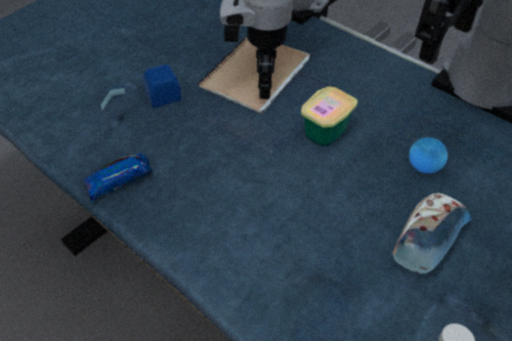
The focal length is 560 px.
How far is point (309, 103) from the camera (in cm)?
101.4
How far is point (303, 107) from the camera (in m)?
1.006
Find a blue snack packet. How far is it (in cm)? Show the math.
Pixel: (121, 175)
Endpoints: (87, 188), (148, 160)
Size in pixels = sqrt((148 - 87)^2 + (188 - 160)^2) = 67 px
True size: about 12.1 cm
Distance = focal length * true size / size in pixels = 560 * 12.1 / 67 = 101.1 cm
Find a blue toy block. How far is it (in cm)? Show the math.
Pixel: (168, 85)
Endpoints: (156, 66), (167, 104)
Size in pixels = sqrt((167 - 156)^2 + (104 - 66)^2) = 40 px
True size: about 8.0 cm
Distance = focal length * true size / size in pixels = 560 * 8.0 / 40 = 112.0 cm
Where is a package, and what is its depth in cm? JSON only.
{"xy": [427, 239], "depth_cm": 81.4}
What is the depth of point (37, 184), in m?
1.976
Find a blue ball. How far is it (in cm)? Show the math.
Pixel: (428, 149)
Endpoints: (428, 137), (428, 172)
Size in pixels = 172 - 137 = 35 px
True size: about 6.0 cm
Distance = focal length * true size / size in pixels = 560 * 6.0 / 35 = 96.0 cm
